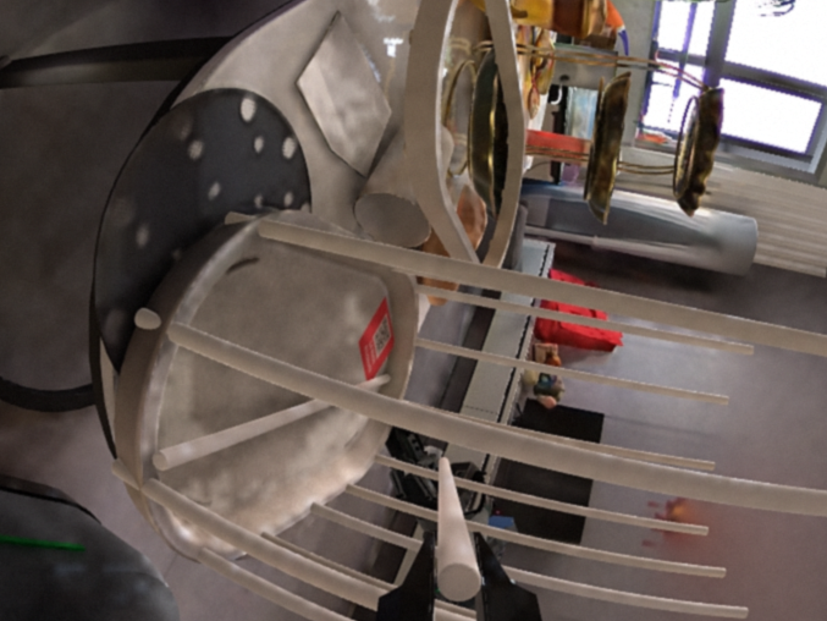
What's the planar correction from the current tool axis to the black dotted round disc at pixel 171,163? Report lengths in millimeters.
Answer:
138 millimeters to the left / 110 millimeters up.
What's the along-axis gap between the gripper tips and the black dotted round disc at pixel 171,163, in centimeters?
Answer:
About 11.8 centimeters.
